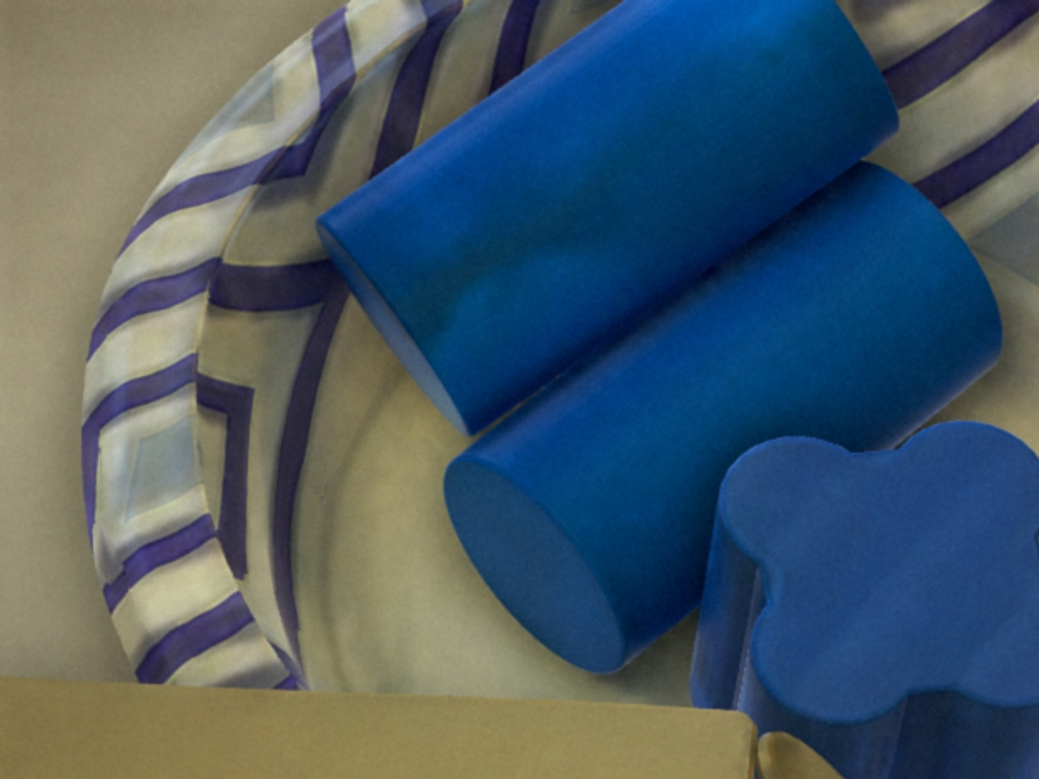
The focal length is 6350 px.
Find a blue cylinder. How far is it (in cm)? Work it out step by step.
Position in the image: (513, 180)
Opposite edges: (381, 337), (840, 9)
Apparent size = √((840 - 381)² + (337 - 9)²) = 564 px
Actual size ≈ 6.1 cm
Distance from the camera = focal length × actual size / apparent size = 6350 × 6.1 / 564 = 68.7 cm
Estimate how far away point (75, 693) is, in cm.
64.2
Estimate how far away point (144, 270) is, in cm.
68.4
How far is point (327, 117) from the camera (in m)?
0.698
